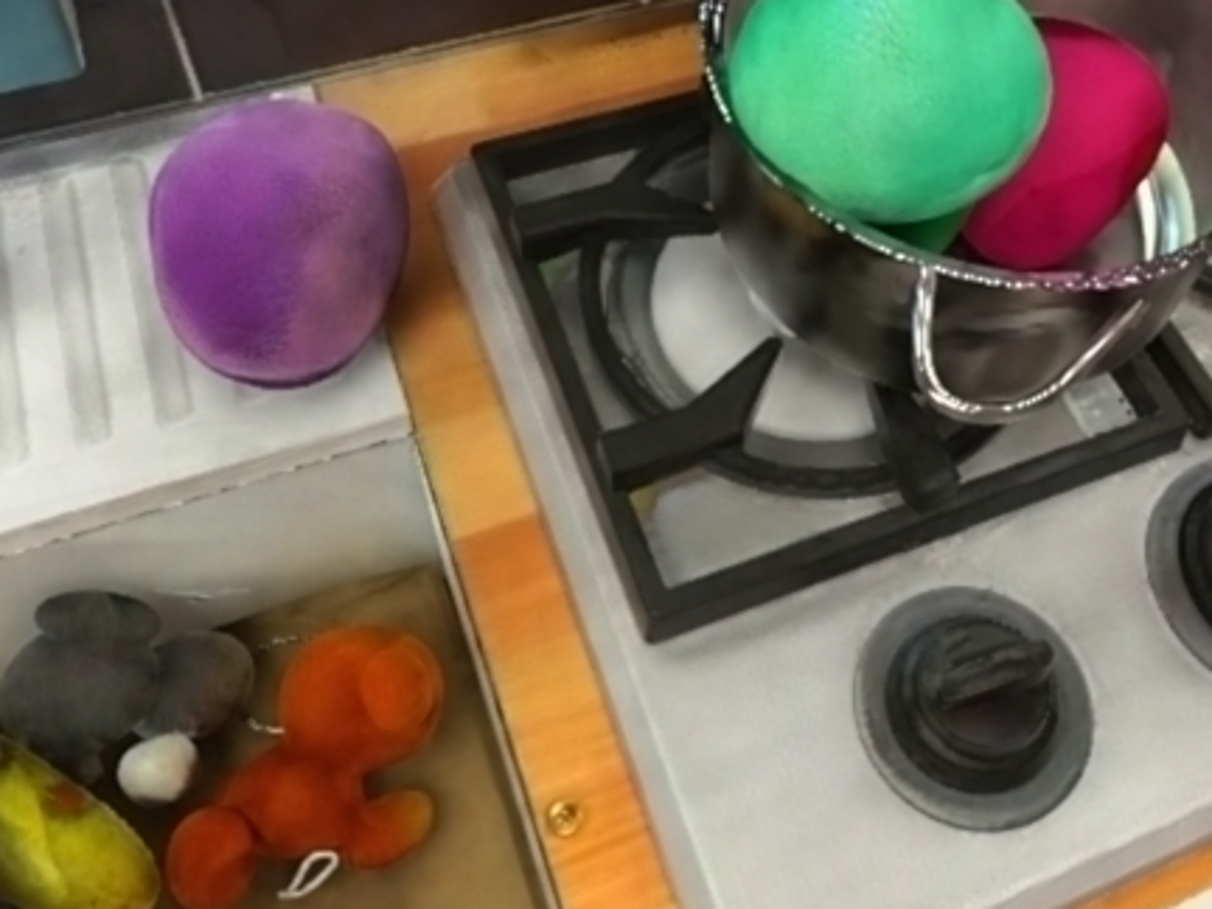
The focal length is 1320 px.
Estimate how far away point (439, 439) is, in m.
0.319
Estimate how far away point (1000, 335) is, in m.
0.264
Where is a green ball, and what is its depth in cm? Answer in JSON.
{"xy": [837, 77], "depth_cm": 24.2}
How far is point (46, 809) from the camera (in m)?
0.306
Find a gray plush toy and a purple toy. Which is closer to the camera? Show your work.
Gray plush toy: at (77, 705), depth ≈ 32.1 cm
Purple toy: at (237, 225), depth ≈ 28.5 cm
Depths: 28.5 < 32.1
Closer: purple toy
